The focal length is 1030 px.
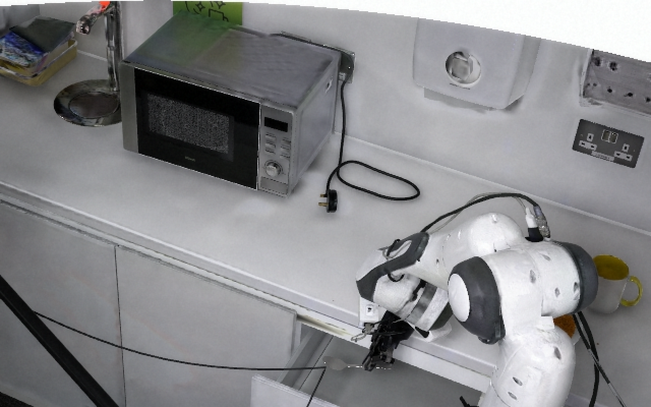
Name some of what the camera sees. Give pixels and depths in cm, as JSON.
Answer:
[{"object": "socket", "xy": [626, 148], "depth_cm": 230.5}, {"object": "silver spoon", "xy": [337, 365], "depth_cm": 205.7}, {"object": "yellow basket", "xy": [49, 73], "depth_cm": 269.1}]

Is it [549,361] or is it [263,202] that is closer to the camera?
[549,361]

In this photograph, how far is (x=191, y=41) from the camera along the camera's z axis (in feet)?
8.01

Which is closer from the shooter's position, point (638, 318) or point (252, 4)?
point (638, 318)

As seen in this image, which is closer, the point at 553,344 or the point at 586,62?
the point at 553,344

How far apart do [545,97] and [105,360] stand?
1.27 m

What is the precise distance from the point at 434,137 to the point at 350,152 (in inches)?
8.53

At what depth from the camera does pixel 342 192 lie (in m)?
2.44

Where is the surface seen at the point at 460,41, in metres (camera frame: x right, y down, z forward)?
(0.286, -0.344, 2.178)

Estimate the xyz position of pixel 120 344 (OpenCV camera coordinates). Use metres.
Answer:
(-0.507, 0.348, 2.539)

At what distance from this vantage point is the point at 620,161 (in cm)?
232.8

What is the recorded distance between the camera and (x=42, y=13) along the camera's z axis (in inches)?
111.41

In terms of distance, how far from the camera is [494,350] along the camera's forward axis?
2.07 metres

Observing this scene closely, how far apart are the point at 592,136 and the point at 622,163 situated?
0.298 ft

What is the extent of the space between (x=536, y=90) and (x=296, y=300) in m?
0.72

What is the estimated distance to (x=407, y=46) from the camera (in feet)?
7.87

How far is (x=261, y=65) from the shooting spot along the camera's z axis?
237.8 centimetres

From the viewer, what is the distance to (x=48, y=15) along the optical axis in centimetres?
282.4
